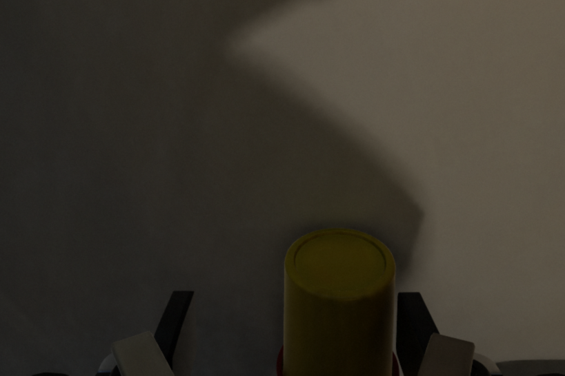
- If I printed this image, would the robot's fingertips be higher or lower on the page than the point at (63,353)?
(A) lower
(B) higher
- B
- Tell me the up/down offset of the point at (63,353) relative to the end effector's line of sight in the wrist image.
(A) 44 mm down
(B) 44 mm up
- A
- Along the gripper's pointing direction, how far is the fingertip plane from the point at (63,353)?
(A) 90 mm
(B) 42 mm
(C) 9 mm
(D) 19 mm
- B
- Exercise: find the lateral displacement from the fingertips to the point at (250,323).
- 17 mm left
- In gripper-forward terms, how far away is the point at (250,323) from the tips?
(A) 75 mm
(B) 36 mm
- B
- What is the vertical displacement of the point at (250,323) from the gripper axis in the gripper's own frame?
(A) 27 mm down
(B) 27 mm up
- A
